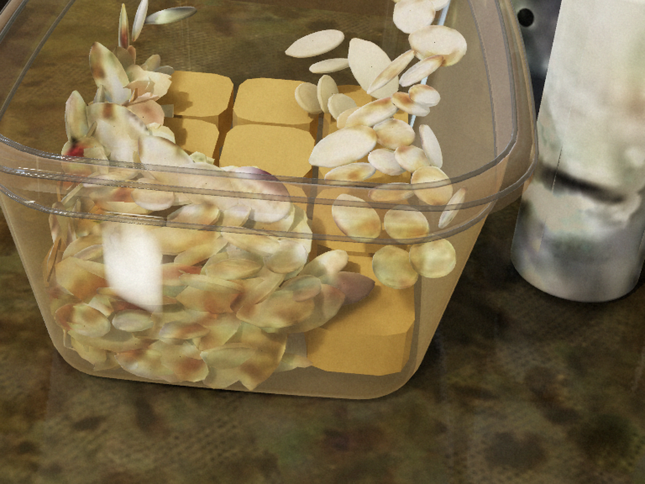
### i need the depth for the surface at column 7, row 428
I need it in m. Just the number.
0.233

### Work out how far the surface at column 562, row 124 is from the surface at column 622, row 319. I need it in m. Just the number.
0.059

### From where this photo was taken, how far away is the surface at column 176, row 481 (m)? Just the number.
0.223

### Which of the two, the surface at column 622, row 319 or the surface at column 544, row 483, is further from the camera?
surface at column 622, row 319

